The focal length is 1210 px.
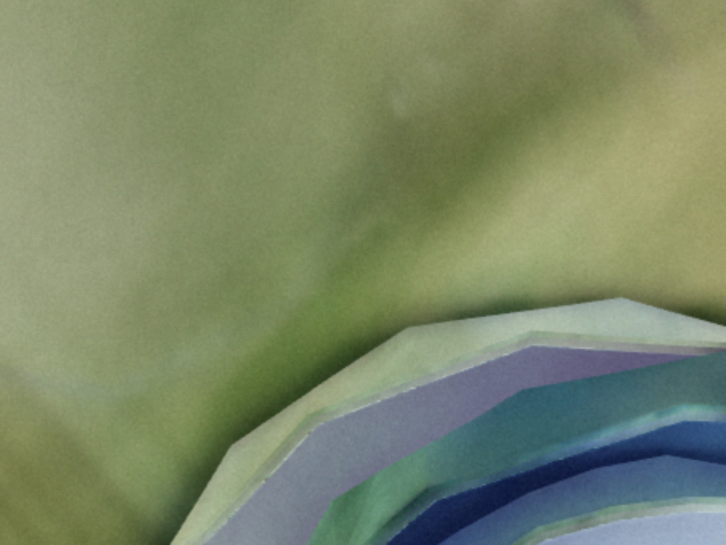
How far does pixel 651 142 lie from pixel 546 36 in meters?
0.022

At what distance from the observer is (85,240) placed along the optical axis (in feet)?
0.566

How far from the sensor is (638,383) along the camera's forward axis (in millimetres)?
159

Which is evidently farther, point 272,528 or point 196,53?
point 272,528

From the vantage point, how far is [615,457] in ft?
0.547

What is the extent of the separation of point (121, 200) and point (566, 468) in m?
0.073

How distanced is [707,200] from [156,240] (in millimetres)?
80

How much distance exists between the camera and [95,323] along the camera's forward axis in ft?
0.579

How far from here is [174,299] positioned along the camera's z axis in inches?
6.93

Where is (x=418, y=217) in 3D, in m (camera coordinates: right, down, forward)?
(0.008, -0.008, 0.174)

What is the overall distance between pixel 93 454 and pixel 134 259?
0.032 metres

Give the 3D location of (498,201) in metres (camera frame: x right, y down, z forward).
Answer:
(0.020, -0.010, 0.174)

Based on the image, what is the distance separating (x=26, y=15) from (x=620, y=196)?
3.42 inches

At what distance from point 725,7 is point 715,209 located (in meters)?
0.029

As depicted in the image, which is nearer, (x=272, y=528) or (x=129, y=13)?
(x=129, y=13)

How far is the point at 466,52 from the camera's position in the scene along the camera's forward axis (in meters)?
0.167

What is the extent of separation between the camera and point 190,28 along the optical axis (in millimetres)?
164

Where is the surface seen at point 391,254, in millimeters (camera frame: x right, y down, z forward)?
(4, -3, 175)

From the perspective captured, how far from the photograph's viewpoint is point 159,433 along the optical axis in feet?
0.599

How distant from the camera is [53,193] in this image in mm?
170

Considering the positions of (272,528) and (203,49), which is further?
(272,528)
